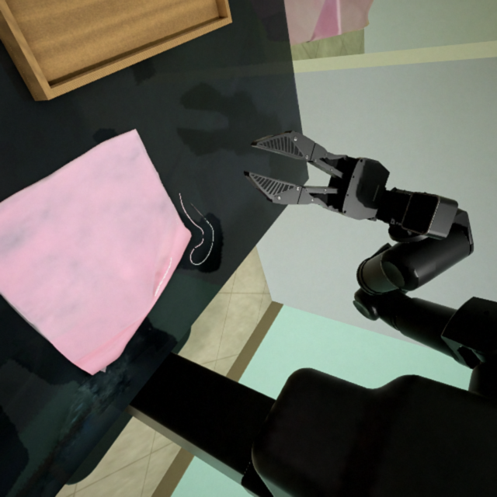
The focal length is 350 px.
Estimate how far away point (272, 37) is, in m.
0.703
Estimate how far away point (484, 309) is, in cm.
54.0
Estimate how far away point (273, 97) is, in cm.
74.6
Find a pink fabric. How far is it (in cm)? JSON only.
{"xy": [64, 256], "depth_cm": 41.9}
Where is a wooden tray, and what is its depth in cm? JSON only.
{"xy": [26, 61], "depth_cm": 33.0}
